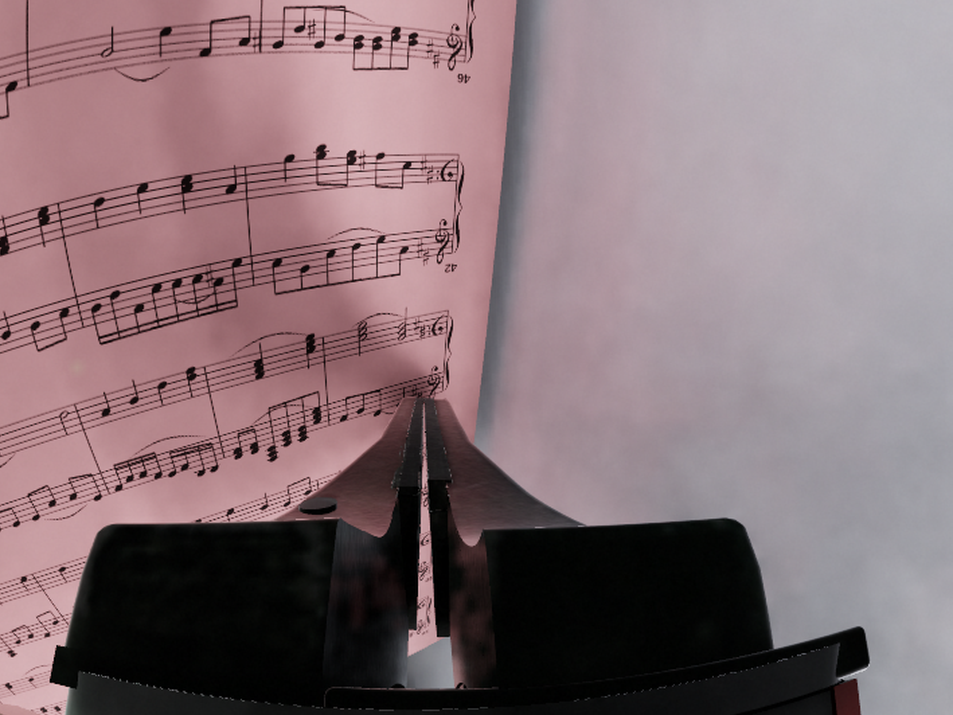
Q1. For the next grasp on the point at (335, 188), shift left or shift right?
A1. Left

Q2. Is the point at (203, 217) on the gripper's line, within 3 cm?
A2. No

Q3. Relative to the hand, does the point at (749, 0) fall on the left or right?
A3. Right

Q4. what's the forward distance to the point at (203, 217) from the fingertips along the gripper's axis
A4. Approx. 0.6 cm

Q5. How much does the wrist need to advance for the fingertips to be even with the point at (749, 0)?
A5. Approx. 2.1 cm

